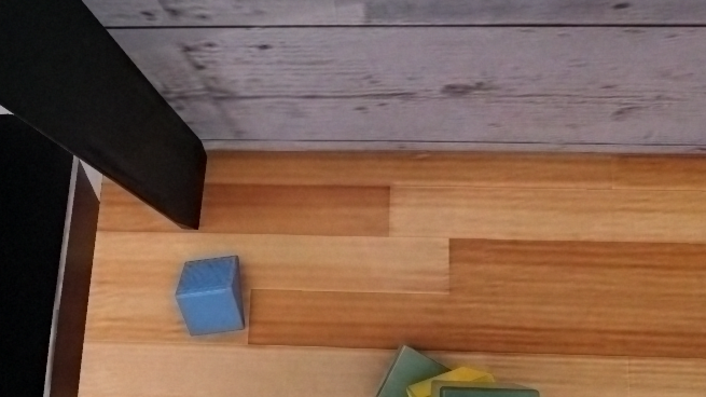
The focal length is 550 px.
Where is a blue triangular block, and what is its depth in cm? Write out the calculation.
Pixel: (218, 306)
Edge pixels: (204, 259), (213, 333)
Size in pixels = √((213 − 204)² + (333 − 259)²) = 75 px
True size ≈ 3.9 cm
Depth = focal length × true size / size in pixels = 550 × 3.9 / 75 = 28.6 cm
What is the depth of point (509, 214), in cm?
29.3
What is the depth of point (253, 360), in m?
0.287
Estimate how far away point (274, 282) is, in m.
0.293
